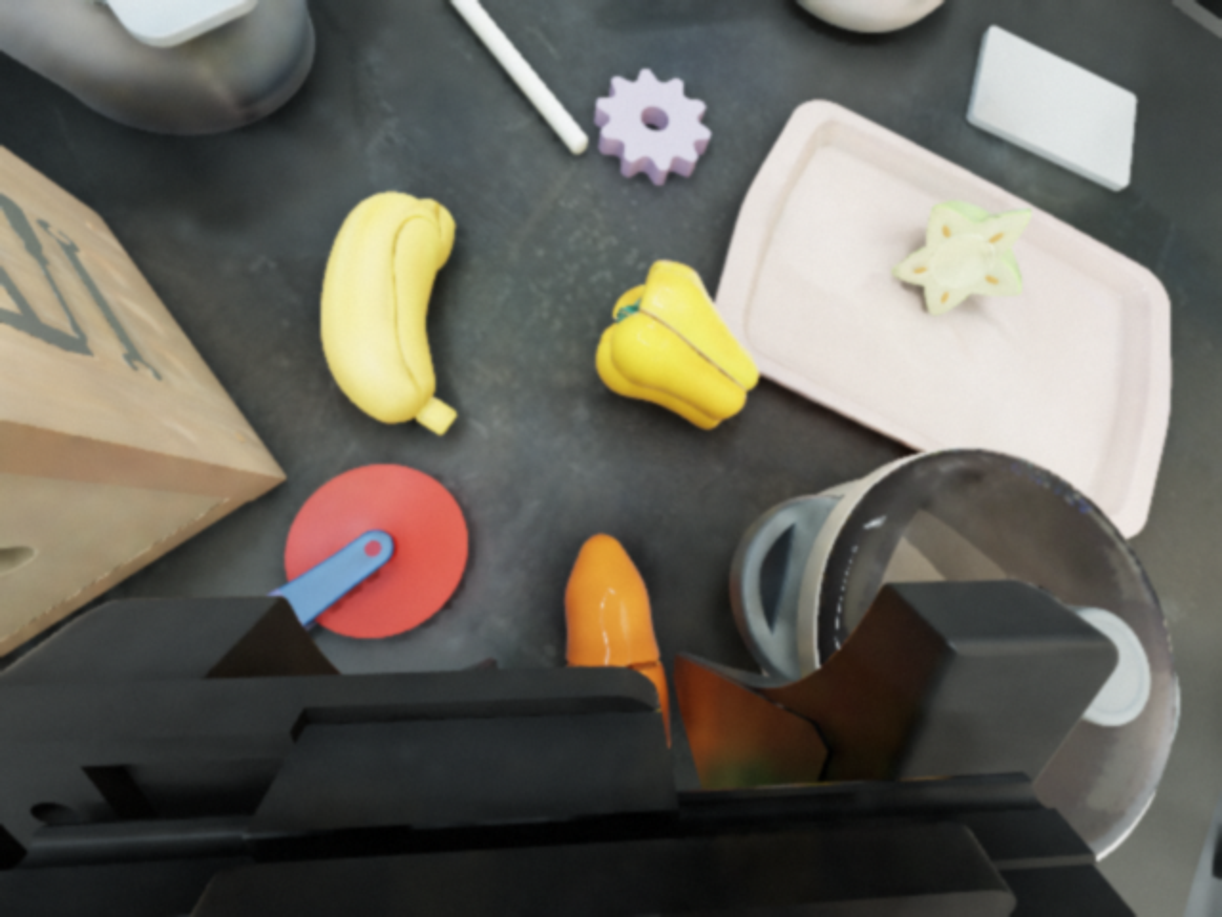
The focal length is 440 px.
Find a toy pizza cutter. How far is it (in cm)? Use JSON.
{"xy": [390, 579], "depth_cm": 15.2}
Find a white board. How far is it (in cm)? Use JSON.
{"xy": [1037, 81], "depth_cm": 25.1}
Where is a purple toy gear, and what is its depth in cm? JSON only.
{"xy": [615, 138], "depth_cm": 19.7}
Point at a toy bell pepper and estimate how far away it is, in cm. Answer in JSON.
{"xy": [644, 367], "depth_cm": 14.4}
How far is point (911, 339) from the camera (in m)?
0.209
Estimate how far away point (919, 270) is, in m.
0.203
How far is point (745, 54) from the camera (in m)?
0.229
